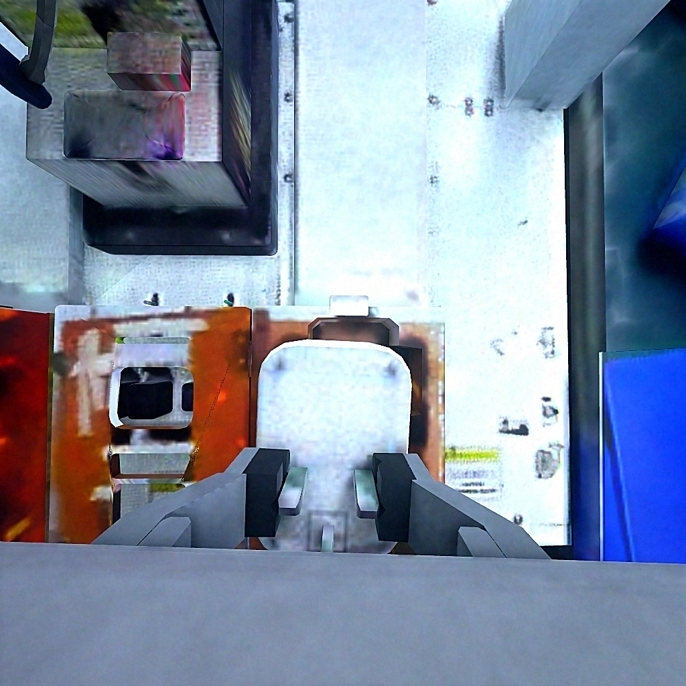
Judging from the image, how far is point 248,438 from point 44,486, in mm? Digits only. 172
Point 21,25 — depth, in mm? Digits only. 140
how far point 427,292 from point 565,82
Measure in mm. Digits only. 217
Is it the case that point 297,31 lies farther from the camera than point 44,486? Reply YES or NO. YES
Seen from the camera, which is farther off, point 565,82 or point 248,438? point 565,82
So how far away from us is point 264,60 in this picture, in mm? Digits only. 204
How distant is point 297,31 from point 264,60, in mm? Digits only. 48
